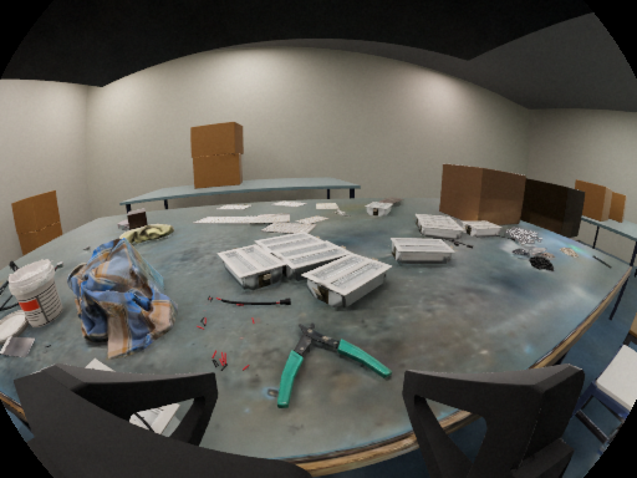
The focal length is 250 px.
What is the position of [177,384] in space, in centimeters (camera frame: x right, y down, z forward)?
(-5.0, 5.1, 6.6)

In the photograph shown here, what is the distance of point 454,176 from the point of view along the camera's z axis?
1052 mm

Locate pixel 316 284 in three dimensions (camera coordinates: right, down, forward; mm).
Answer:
(-3, 80, 430)

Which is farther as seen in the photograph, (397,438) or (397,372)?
(397,372)

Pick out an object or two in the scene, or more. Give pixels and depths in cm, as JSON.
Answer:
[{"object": "green wire stripper pliers", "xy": [285, 384], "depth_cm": 24.2}, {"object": "white tub", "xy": [44, 274], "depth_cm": 25.7}, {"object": "blue checked cloth", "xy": [113, 294], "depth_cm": 27.3}, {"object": "white led housing", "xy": [360, 275], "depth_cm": 46.6}]

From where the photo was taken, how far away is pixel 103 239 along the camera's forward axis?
771mm

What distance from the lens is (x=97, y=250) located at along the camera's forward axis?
0.996 ft

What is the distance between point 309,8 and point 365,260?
509 millimetres

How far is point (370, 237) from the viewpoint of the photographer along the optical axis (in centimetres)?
78.8

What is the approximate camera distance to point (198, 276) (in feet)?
1.674

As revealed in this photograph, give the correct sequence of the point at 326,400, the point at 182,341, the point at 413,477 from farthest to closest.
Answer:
the point at 413,477, the point at 182,341, the point at 326,400

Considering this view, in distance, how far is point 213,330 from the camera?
340mm

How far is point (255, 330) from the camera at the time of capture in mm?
348

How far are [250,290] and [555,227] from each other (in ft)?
6.268

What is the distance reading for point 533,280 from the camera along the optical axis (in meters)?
0.446

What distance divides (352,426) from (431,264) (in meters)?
0.468

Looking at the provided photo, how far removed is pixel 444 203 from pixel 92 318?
4.565 ft

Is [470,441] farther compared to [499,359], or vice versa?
[470,441]
